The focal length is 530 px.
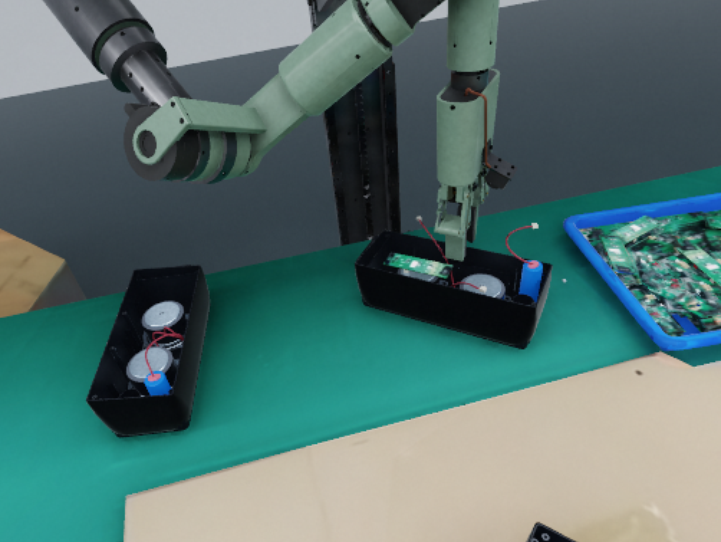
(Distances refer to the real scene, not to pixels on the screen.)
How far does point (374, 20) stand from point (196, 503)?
0.466m

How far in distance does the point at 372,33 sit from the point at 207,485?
45.0 centimetres

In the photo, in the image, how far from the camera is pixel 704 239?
73.1cm

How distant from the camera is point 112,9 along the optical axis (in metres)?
0.520

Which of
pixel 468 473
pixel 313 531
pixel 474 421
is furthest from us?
pixel 474 421

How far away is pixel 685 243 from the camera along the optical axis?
0.726 m

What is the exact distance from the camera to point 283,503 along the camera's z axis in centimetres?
47.9

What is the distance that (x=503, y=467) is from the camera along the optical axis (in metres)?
0.494

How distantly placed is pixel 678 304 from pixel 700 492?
0.802 ft

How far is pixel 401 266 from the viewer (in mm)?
677

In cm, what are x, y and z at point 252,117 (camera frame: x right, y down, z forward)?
(-11.0, -15.5, 53.6)

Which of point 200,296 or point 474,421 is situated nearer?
point 474,421

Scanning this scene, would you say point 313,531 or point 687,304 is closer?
point 313,531

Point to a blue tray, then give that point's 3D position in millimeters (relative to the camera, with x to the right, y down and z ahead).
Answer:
(589,220), at (320, -70, 769)

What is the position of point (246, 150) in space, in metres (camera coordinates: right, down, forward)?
(-0.118, -0.124, 0.544)

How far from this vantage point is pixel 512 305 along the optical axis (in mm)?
589

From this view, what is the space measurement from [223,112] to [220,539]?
0.388 m

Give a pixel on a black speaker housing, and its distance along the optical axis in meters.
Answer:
(494, 306), 0.600 meters

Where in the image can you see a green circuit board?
(440,272)

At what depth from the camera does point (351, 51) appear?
1.572 ft
